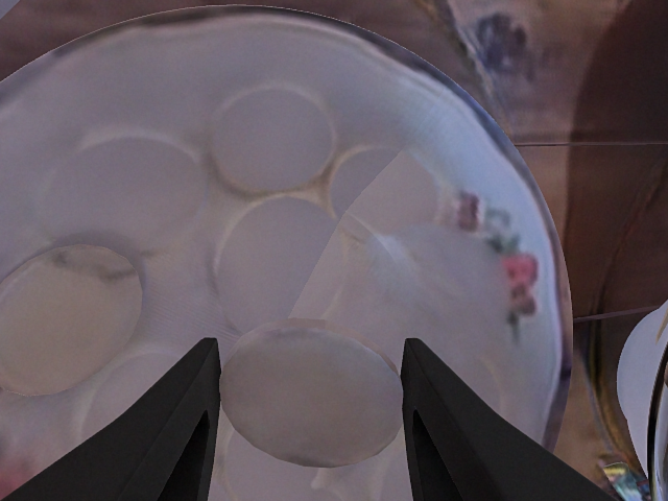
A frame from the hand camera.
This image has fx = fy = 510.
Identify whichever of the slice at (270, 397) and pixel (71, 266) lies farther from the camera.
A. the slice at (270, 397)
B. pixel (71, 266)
B
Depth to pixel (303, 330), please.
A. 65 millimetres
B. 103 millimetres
B
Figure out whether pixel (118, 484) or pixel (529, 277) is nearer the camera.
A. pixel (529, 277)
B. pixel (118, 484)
B
